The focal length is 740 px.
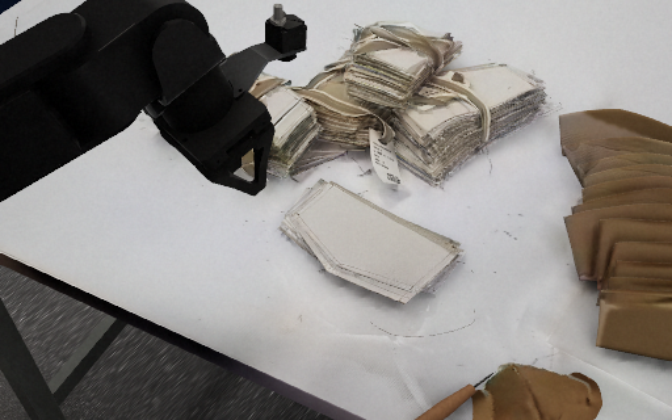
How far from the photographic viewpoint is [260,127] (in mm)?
562

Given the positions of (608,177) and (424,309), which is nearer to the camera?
(424,309)

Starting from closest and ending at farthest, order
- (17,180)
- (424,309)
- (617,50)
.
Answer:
(17,180) < (424,309) < (617,50)

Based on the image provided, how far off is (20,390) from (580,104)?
0.997 metres

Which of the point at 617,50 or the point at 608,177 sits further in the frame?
the point at 617,50

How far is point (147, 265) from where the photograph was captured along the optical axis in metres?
0.754

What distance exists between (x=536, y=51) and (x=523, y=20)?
0.281 ft

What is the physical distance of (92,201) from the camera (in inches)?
32.59

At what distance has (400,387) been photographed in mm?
640

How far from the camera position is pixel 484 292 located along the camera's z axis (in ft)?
2.343

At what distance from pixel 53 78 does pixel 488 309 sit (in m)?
0.434

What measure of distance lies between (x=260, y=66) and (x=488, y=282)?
1.020ft

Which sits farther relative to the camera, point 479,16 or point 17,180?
point 479,16

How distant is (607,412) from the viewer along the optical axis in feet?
2.021

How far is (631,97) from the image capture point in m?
0.933

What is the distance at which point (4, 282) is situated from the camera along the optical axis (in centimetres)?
191.3

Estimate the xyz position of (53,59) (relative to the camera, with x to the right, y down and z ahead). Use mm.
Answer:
(-174, -93, 459)

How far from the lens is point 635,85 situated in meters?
0.951

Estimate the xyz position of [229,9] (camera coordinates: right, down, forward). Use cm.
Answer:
(-16.3, -30.5, 113.2)

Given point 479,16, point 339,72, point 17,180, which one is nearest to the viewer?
point 17,180

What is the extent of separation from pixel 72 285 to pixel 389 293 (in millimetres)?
314

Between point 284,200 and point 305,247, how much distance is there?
81mm

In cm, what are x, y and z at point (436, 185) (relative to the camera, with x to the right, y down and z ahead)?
(11.1, -2.7, 82.2)
